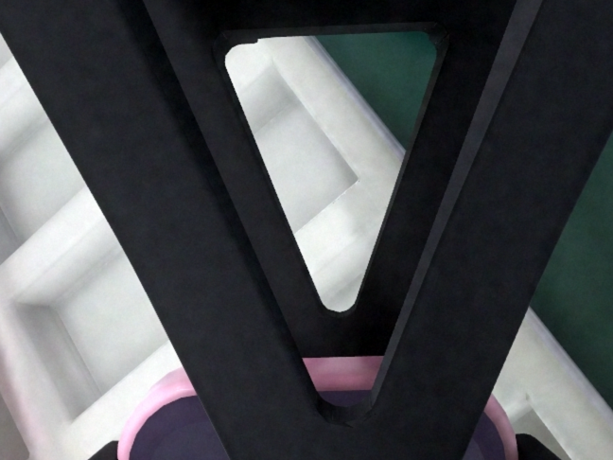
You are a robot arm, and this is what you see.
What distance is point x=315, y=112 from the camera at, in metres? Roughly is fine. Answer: 0.25
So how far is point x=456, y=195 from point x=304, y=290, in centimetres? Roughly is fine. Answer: 6
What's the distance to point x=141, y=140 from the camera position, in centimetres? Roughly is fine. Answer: 7
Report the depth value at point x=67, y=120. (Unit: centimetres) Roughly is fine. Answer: 7
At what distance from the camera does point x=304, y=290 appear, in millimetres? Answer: 128
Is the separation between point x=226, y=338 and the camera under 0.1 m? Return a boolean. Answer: True
